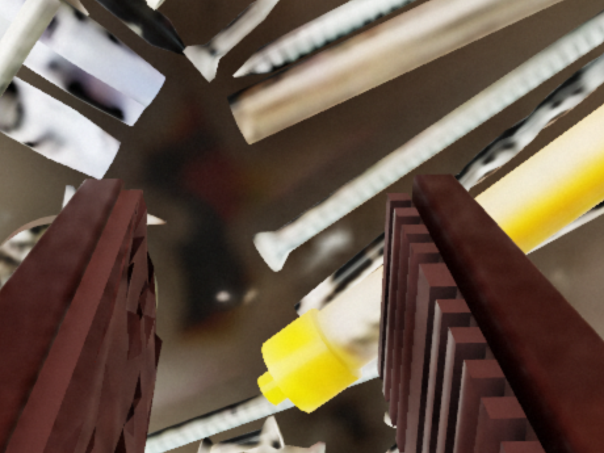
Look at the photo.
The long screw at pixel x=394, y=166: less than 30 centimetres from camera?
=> yep
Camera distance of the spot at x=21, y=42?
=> 11.0 centimetres
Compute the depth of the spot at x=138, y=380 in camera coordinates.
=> 6.7 centimetres
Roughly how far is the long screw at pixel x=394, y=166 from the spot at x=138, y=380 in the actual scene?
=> 7.5 centimetres
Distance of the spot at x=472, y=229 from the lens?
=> 6.5 centimetres
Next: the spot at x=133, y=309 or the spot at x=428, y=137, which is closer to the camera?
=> the spot at x=133, y=309
